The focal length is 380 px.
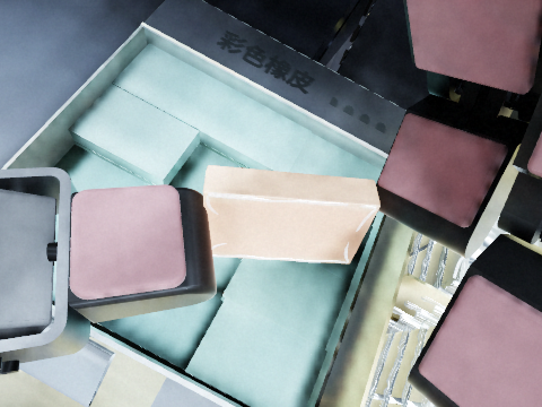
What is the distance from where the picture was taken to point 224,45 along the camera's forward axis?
6.70 inches

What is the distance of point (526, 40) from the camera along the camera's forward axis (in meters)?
0.06

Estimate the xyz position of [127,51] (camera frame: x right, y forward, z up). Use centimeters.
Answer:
(-6.0, 16.5, 6.4)

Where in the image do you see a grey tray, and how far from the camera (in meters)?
(176, 25), 0.170 meters

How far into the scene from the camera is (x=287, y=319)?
0.451ft

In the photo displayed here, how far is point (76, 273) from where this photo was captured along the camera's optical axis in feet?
0.24

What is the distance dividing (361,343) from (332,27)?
17.9cm

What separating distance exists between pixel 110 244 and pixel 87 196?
11mm

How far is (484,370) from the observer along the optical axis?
5.8cm

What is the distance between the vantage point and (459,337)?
0.201ft

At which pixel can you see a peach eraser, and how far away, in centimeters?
[309, 205], 9.0 centimeters

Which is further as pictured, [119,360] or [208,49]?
[119,360]

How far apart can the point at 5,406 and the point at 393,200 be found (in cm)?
111.6

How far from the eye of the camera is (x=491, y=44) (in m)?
0.06

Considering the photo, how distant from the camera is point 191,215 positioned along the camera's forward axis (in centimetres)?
8.5

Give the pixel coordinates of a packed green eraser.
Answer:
(262, 285)

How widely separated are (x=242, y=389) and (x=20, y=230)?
3.30 inches

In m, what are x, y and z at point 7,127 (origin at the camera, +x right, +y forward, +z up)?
(-0.111, 0.169, 0.032)

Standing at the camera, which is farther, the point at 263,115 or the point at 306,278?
the point at 263,115

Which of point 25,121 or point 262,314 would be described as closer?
point 262,314
